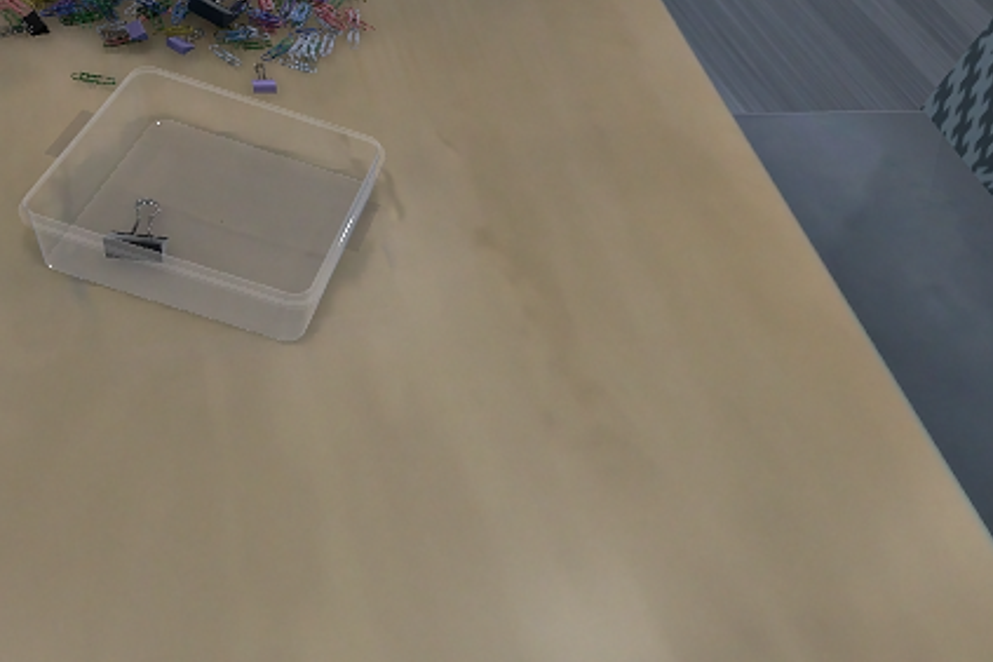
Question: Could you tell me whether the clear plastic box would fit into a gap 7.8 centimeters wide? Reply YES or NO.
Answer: NO.

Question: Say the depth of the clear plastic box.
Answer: 55.7 centimeters, roughly.

